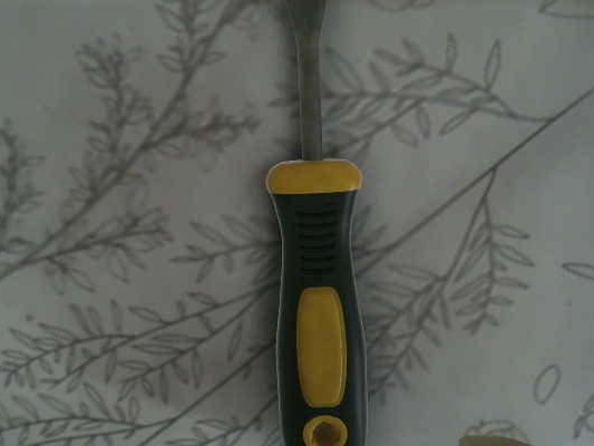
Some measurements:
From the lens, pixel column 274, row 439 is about 142 millimetres away.
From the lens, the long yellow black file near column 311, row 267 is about 123 millimetres away.
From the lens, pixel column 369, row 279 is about 136 millimetres away.
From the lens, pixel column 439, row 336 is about 139 millimetres away.
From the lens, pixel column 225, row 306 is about 137 millimetres away.
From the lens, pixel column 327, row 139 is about 131 millimetres away.
